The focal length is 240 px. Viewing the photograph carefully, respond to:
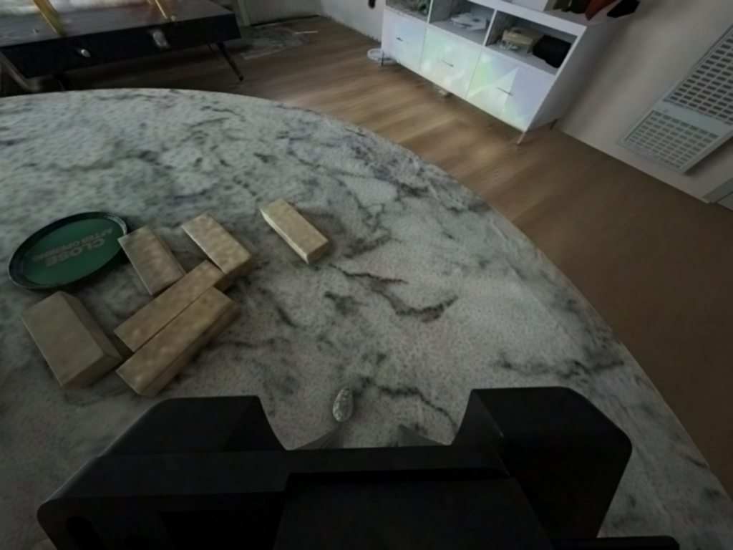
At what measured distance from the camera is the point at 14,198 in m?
0.247

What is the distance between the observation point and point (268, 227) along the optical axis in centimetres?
24.2

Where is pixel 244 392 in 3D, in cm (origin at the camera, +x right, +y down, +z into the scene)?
(-8.3, 8.0, 16.4)

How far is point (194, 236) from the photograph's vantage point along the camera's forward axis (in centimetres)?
21.3

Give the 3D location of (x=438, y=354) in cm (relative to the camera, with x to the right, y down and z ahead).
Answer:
(5.5, 6.1, 18.3)

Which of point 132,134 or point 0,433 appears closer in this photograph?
point 0,433

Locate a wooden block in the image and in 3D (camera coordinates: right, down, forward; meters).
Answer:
(185, 337), at (-0.126, 0.043, 0.167)

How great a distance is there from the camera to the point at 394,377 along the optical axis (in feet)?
0.568

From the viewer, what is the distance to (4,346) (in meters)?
0.173

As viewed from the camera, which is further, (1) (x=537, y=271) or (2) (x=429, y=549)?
(1) (x=537, y=271)

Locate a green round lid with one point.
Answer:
(96, 251)

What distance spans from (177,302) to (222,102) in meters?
0.350

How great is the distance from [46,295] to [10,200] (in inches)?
5.87

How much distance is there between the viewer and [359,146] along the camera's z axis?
12.69 inches

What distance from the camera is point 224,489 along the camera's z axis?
29 millimetres

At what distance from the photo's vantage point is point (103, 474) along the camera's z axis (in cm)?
3.1

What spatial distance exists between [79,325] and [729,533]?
42.4cm

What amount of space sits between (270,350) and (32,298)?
19.8 cm
